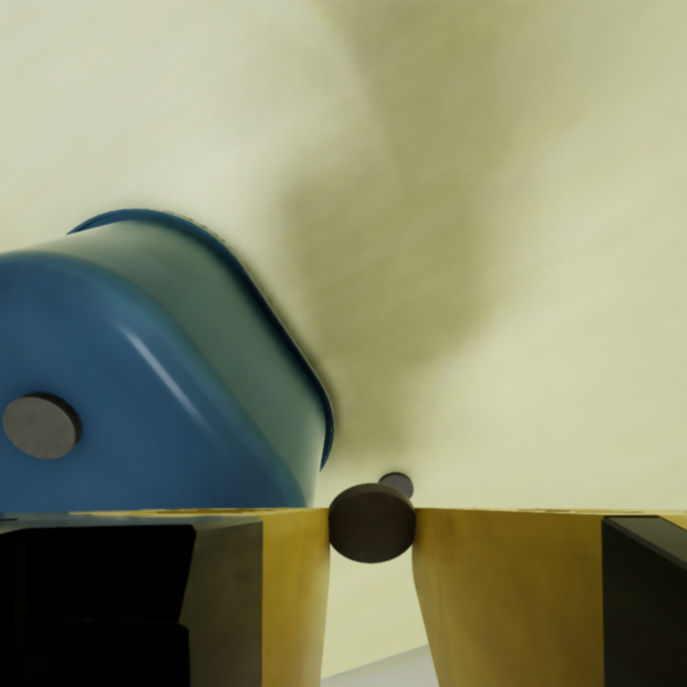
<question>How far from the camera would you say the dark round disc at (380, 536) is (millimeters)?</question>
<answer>Around 79 mm</answer>
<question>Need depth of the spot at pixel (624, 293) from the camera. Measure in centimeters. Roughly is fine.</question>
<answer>Around 17 cm</answer>
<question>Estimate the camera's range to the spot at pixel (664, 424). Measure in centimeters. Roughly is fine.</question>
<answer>Around 19 cm</answer>
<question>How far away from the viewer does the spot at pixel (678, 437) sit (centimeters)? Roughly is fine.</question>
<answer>Around 19 cm</answer>
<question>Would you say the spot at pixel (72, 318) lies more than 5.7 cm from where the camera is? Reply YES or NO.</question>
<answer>YES</answer>
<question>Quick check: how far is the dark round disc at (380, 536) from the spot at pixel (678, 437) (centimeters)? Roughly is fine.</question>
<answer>Around 19 cm</answer>
